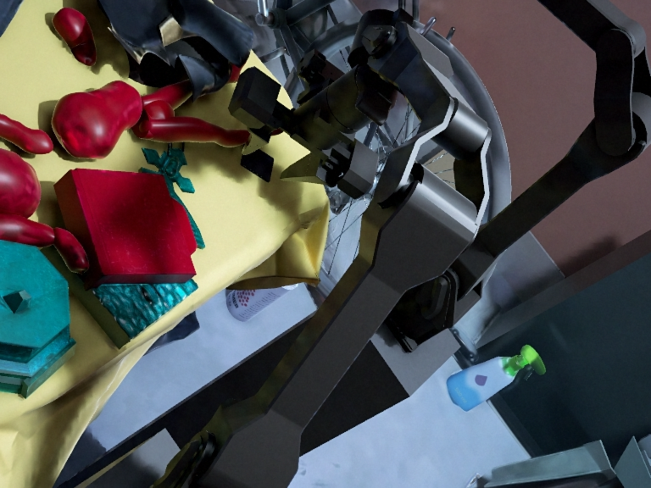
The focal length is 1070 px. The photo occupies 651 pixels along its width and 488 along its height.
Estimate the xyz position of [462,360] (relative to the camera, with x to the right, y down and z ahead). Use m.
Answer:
(0.328, 0.279, 2.560)

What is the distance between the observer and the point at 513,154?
8.962ft

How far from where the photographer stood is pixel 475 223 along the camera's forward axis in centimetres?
85.0

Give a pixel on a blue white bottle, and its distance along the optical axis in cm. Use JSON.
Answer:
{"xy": [492, 375], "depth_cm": 242.8}

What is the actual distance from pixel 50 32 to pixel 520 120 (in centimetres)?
173.5

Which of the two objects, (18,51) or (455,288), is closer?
(18,51)

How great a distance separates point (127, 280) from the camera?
1.001 meters

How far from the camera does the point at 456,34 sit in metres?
2.668

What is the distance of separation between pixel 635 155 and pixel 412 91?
0.239 meters

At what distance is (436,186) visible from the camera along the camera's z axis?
83.6 cm

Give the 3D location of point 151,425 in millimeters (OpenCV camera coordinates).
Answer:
(-244, 255, 1499)

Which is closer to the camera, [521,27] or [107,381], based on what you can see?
[107,381]

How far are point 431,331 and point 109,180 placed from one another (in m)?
0.435

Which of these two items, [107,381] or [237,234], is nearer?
[107,381]

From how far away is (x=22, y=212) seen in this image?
3.163ft

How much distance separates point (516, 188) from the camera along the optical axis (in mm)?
2767

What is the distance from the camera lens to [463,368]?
256.9cm

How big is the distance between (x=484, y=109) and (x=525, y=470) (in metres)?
0.800
